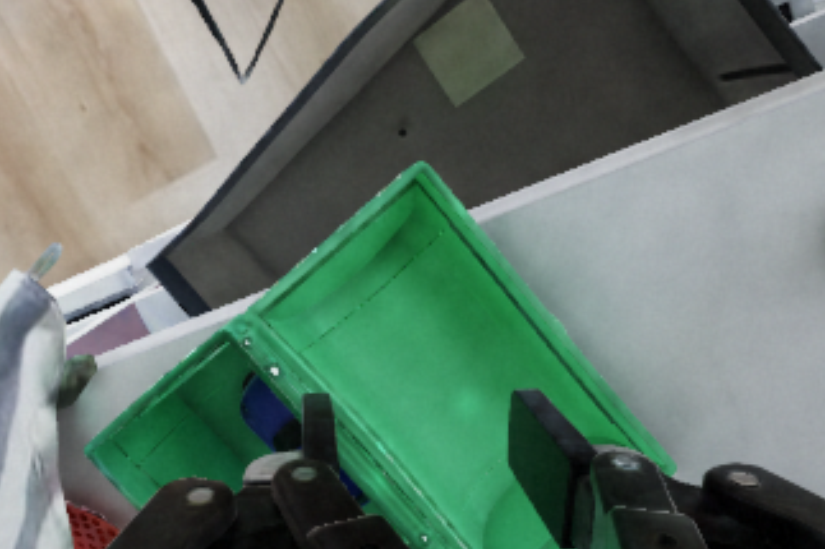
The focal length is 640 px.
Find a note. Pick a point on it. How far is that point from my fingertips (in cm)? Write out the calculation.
Where the fingertips would meet: pixel (419, 422), depth: about 16.7 cm
Note: pixel (458, 62), depth: about 39.9 cm
Forward = object depth - fingertip depth = 39.9 - 16.7 = 23.2 cm
Right of the fingertips: about 5.8 cm
Down from the fingertips: about -18.0 cm
Total distance = sqrt(forward^2 + right^2 + down^2) = sqrt(23.2^2 + 5.8^2 + (-18.0)^2) = 29.9 cm
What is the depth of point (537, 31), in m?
0.385
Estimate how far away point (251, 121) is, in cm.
85.5
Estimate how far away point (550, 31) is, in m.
0.383
